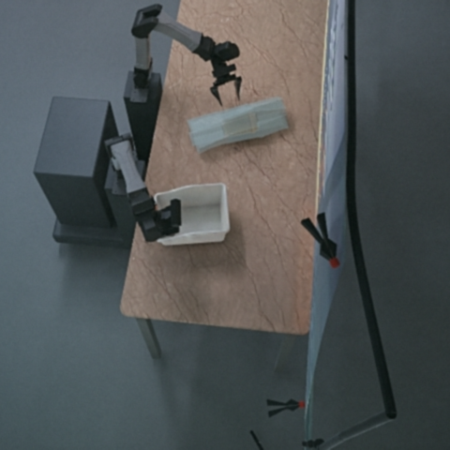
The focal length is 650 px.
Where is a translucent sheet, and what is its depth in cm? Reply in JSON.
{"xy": [220, 132], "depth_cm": 259.0}
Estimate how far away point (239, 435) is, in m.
2.879
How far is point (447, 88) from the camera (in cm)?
363.1
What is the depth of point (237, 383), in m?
2.975
